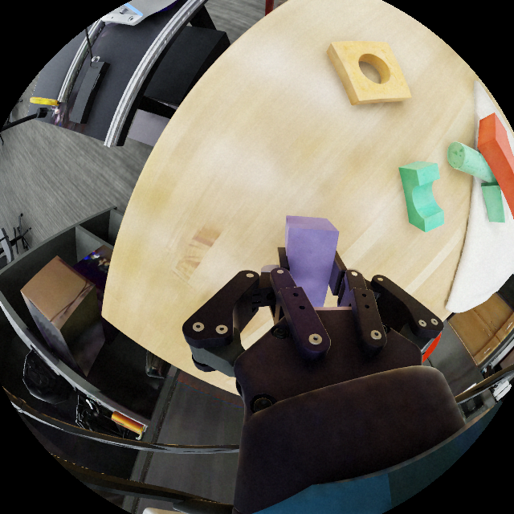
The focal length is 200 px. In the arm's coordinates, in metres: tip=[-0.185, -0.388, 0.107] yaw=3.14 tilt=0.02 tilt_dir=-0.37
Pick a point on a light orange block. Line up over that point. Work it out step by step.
Light orange block: pixel (343, 61)
Where the gripper would land: (297, 231)
Offset right in the image ~ 0.037 m
Offset up in the image ~ 0.196 m
Image right, in the arm's axes = (cos(yaw), sin(yaw)) = (cos(3.14), sin(3.14)) = (-1.000, 0.002)
Image up, in the arm's axes = (-sin(yaw), cos(yaw)) = (-0.002, -1.000)
Move = offset right * image right + offset up * image up = 0.037 * (-1.000, 0.002) + 0.196 * (-0.002, -1.000) = (-0.037, -0.196) m
Target = tip + move = (-0.185, -0.388) + (-0.037, -0.196) = (-0.222, -0.584) m
Length of the move = sqrt((-0.037)**2 + (-0.196)**2) = 0.199 m
Lined up to begin with (within 0.02 m)? 0.199 >= 0.02, so no
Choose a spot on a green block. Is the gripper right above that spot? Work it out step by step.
Green block: pixel (455, 161)
Where the gripper would land: (297, 231)
Offset right in the image ~ 0.205 m
Offset up in the image ~ 0.123 m
Image right, in the arm's axes = (cos(yaw), sin(yaw)) = (cos(3.14), sin(3.14)) = (-1.000, 0.002)
Image up, in the arm's axes = (-sin(yaw), cos(yaw)) = (-0.002, -1.000)
Move = offset right * image right + offset up * image up = 0.205 * (-1.000, 0.002) + 0.123 * (-0.002, -1.000) = (-0.205, -0.123) m
Target = tip + move = (-0.185, -0.388) + (-0.205, -0.123) = (-0.390, -0.511) m
Length of the move = sqrt((-0.205)**2 + (-0.123)**2) = 0.239 m
Lined up (within 0.02 m)? 0.239 >= 0.02, so no
